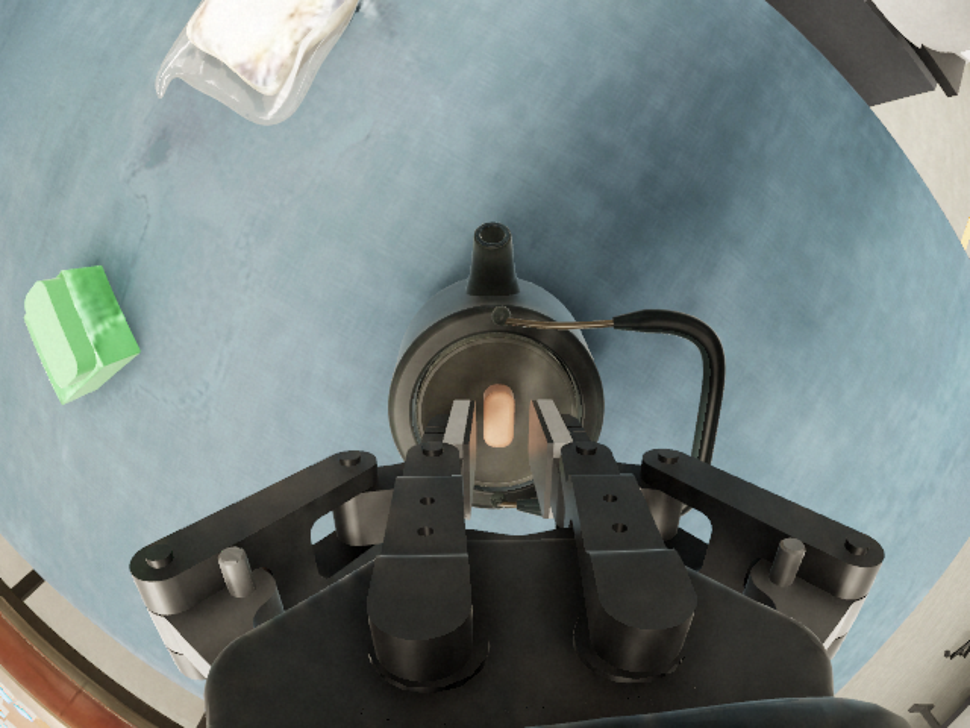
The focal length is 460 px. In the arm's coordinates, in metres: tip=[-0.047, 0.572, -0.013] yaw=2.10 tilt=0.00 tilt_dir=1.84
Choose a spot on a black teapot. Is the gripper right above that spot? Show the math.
Black teapot: at (420, 346)
Where the gripper would land: (501, 418)
Gap right in the picture ~ -0.028 m
Gap up in the picture ~ 0.024 m
Picture right, in the arm's axes = (cos(yaw), sin(yaw)) = (cos(2.10), sin(2.10)) = (-0.505, 0.863)
Picture up, in the arm's axes = (-sin(yaw), cos(yaw)) = (-0.863, -0.505)
Move = gap right * picture right + gap up * picture up = -0.028 * (-0.505, 0.863) + 0.024 * (-0.863, -0.505) = (-0.007, -0.036) m
Goal = tip + move = (-0.047, 0.572) + (-0.007, -0.036) = (-0.054, 0.536) m
Distance to move = sqrt((-0.007)**2 + (-0.036)**2) = 0.037 m
Lined up (within 0.02 m)? 0.037 >= 0.02, so no
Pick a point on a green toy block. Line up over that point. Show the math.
Green toy block: at (55, 319)
Where the gripper would land: (501, 418)
Gap right in the picture ~ -0.230 m
Gap up in the picture ~ 0.039 m
Picture right, in the arm's axes = (cos(yaw), sin(yaw)) = (cos(2.10), sin(2.10)) = (-0.505, 0.863)
Picture up, in the arm's axes = (-sin(yaw), cos(yaw)) = (-0.863, -0.505)
Move = gap right * picture right + gap up * picture up = -0.230 * (-0.505, 0.863) + 0.039 * (-0.863, -0.505) = (0.082, -0.218) m
Goal = tip + move = (-0.047, 0.572) + (0.082, -0.218) = (0.035, 0.354) m
Distance to move = sqrt(0.082**2 + (-0.218)**2) = 0.233 m
Already lined up (within 0.02 m)? 0.233 >= 0.02, so no
